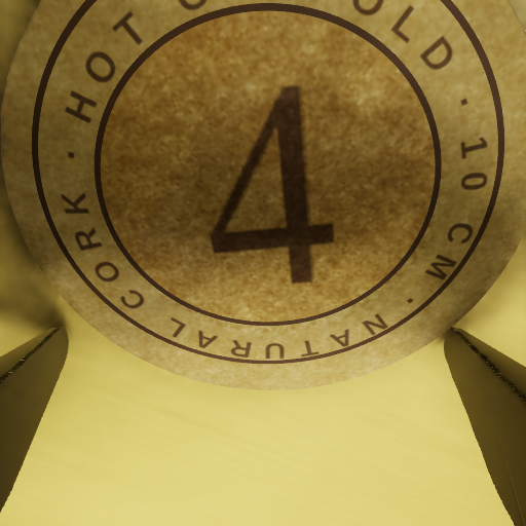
Sideways distance, fingertips to pixel (80,491)? Give it in centimetres. Reply in plain English. -> Probably 5.1 centimeters to the left.
Sideways adjustment for pixel (78,524)? Give it in centimetres. Reply in plain English. -> Probably 5.4 centimeters to the left.
Pixel (478,517) is the target. How far do I shift sideways and vertically to align? Give it in centimetres. Reply in plain English. -> 6.6 centimeters to the right and 6.9 centimeters down to line up with pixel (478,517).
